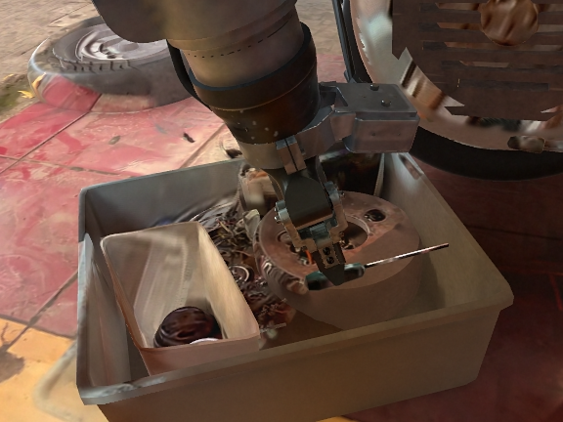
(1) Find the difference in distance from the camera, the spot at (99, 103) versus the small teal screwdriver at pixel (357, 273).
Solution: 0.560 m
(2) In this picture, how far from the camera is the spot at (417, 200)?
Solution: 0.535 m
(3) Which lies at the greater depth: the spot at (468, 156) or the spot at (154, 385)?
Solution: the spot at (468, 156)
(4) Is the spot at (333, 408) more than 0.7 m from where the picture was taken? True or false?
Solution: false
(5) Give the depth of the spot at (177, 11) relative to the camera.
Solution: 0.238 m
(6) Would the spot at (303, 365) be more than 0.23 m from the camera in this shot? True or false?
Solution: true
